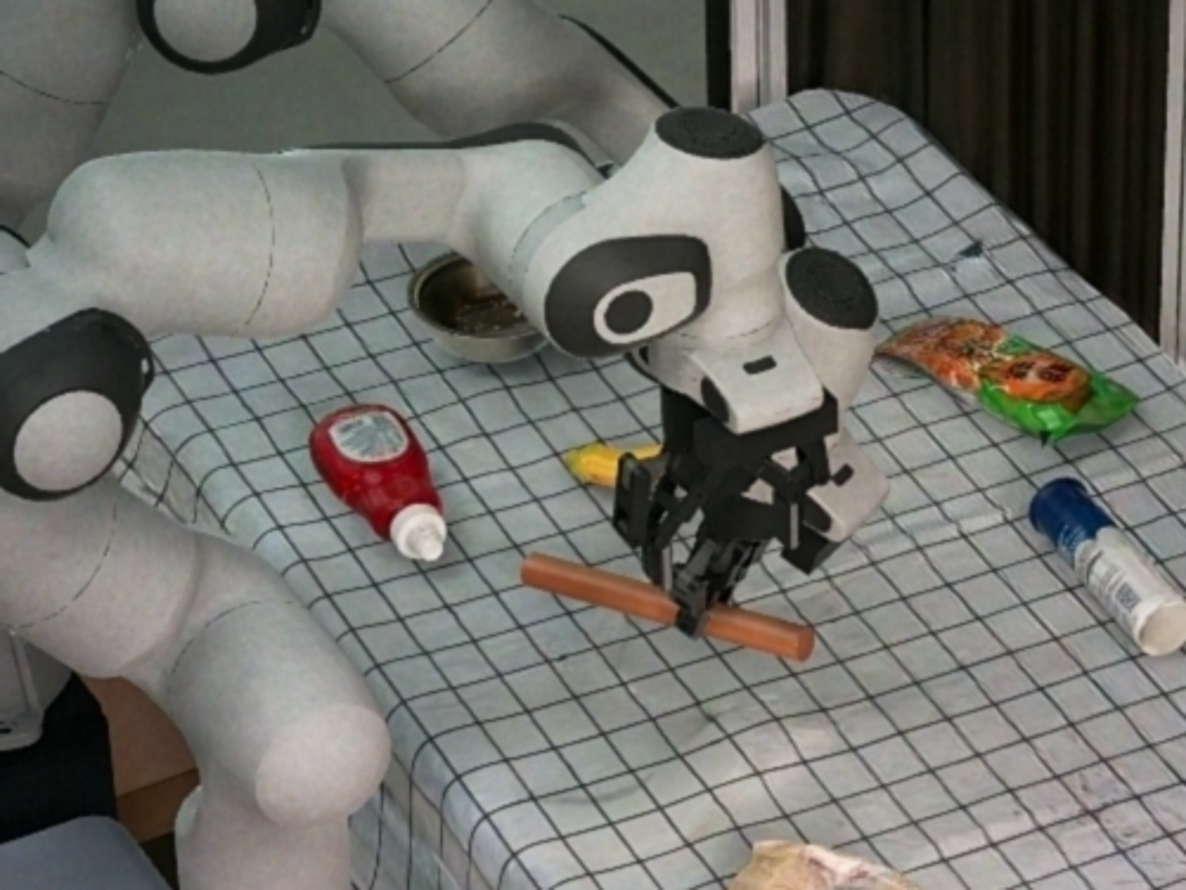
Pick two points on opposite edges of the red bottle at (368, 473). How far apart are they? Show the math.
True span: about 7.5 cm
Edges: (333, 492), (421, 446)
Span in pixels = sqrt((421 - 333)^2 + (492 - 446)^2) = 99 px
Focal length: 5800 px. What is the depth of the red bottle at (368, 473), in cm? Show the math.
Depth = focal length * true span / span in pixels = 5800 * 7.5 / 99 = 439.4 cm
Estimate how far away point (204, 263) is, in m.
3.385
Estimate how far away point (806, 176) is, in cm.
474.0
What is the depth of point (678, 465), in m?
3.716
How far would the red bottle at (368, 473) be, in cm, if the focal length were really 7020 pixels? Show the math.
Depth = focal length * true span / span in pixels = 7020 * 7.5 / 99 = 531.8 cm
